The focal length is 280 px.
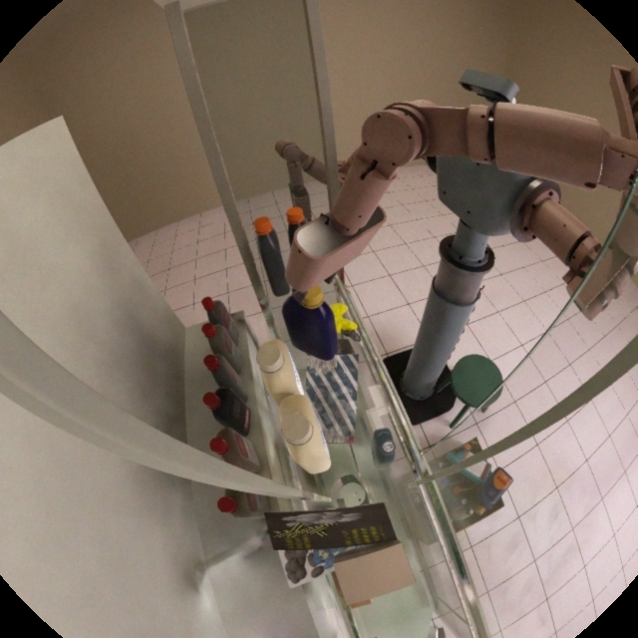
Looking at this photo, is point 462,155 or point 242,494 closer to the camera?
point 462,155

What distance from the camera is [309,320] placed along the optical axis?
0.569 metres

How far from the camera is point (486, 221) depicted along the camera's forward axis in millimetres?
541

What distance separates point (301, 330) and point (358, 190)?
0.389 meters

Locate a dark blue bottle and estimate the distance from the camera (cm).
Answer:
(321, 324), 56.8 cm

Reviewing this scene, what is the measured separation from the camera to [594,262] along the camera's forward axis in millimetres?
113

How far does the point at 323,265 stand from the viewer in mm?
344

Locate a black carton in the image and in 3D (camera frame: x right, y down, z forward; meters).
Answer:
(365, 526), at (0.074, 0.332, 0.361)

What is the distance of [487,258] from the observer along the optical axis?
29.21 inches

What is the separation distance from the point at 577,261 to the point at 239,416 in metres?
0.942

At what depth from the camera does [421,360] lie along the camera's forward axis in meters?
1.173

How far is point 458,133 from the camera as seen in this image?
200mm

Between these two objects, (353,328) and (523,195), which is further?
(353,328)

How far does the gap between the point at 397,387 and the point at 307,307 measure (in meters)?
1.131

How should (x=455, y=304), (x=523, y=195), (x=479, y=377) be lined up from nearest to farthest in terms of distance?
1. (x=523, y=195)
2. (x=455, y=304)
3. (x=479, y=377)

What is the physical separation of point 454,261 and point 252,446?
843mm

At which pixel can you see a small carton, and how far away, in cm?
[365,572], 29.9 cm

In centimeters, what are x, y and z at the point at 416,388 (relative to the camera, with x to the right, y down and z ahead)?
(50.1, 35.7, 136.5)

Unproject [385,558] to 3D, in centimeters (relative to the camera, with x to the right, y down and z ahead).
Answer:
(10.0, 36.3, 31.0)

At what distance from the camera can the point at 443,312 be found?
2.932 ft
